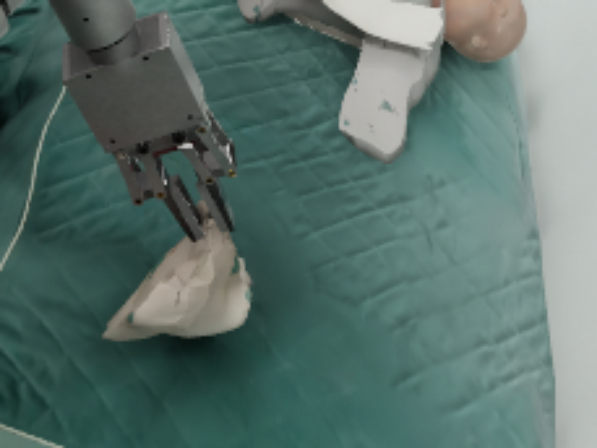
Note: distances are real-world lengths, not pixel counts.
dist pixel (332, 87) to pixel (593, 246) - 1 ft
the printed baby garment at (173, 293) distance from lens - 3 ft
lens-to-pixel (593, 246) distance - 5 ft
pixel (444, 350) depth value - 4 ft
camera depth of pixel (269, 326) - 4 ft
